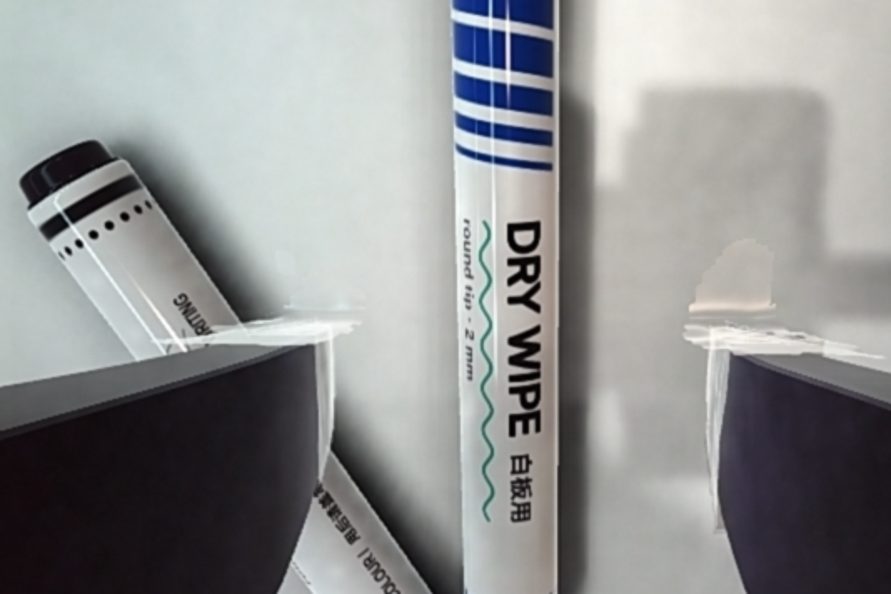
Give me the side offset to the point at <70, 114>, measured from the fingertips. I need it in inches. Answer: Best guess: 2.7 in to the left.
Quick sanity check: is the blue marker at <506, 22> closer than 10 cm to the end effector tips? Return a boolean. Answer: true
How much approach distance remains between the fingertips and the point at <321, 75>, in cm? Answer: Estimated 3.5 cm.
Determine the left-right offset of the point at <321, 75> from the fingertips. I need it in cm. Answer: 3.0 cm to the left, roughly.
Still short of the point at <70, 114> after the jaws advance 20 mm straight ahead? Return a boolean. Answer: true
